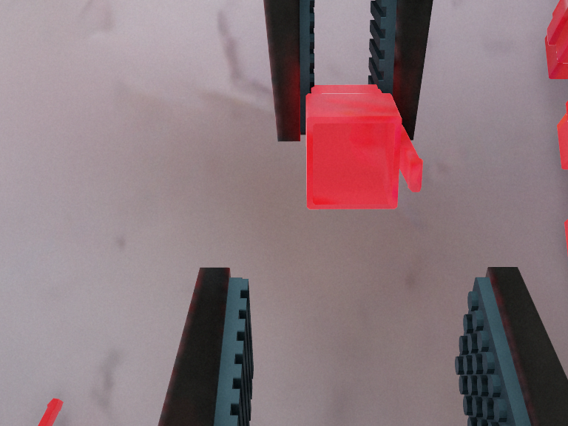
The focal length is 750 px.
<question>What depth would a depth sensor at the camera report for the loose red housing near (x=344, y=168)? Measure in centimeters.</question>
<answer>roughly 15.1 cm</answer>
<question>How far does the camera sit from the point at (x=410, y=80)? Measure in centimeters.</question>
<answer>roughly 15.3 cm</answer>
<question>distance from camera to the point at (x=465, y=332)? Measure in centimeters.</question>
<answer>roughly 12.1 cm</answer>
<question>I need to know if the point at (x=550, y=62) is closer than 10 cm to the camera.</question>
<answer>no</answer>
